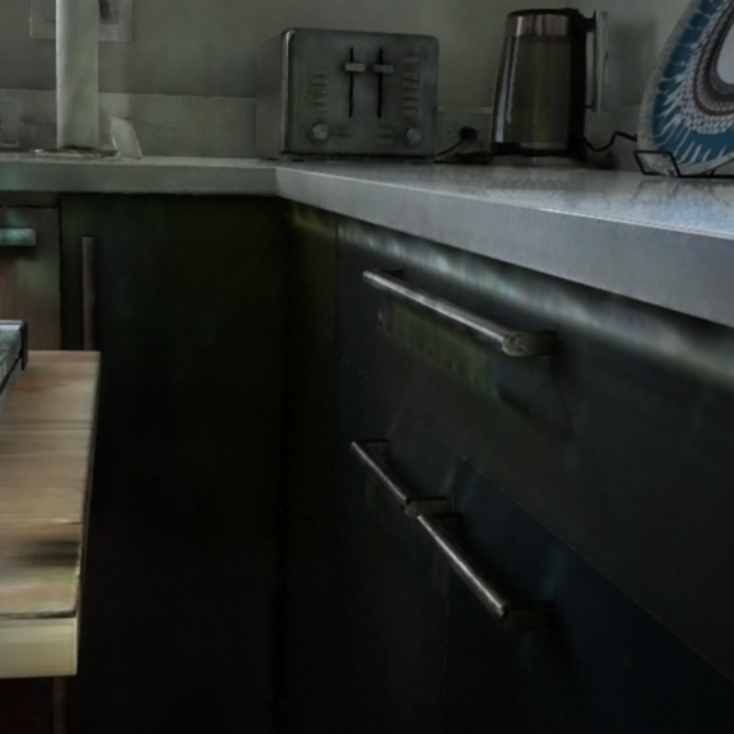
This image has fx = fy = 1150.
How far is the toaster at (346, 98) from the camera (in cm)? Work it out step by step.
True span ≈ 19.6 cm
Endpoints: (345, 160), (349, 30)
Span in pixels = √((349 - 345)² + (160 - 30)²) = 130 px
Distance from the camera = focal length × true span / span in pixels = 1150 × 19.6 / 130 = 173.4 cm
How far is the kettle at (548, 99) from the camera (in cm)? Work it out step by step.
True span ≈ 23.2 cm
Endpoints: (547, 155), (552, 9)
Span in pixels = √((552 - 547)² + (155 - 9)²) = 146 px
Distance from the camera = focal length × true span / span in pixels = 1150 × 23.2 / 146 = 182.7 cm
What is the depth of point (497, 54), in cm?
212.9
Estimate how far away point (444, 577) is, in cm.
86.3
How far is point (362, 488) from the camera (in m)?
1.11
